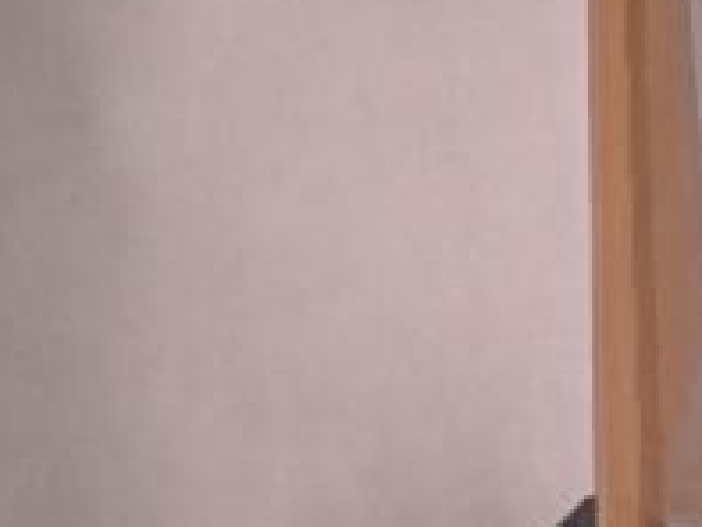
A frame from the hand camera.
Question: The spot at pixel column 582, row 5 is how far from the camera?
Answer: 0.24 m.

Question: How far does the spot at pixel column 215, row 318 sit from the spot at pixel column 130, row 62?
Answer: 0.06 m.

Question: Report the depth value at the spot at pixel column 158, row 197.
Answer: 0.24 m.

Question: What's the range from the camera to the spot at pixel column 215, row 318?
Answer: 0.23 m.

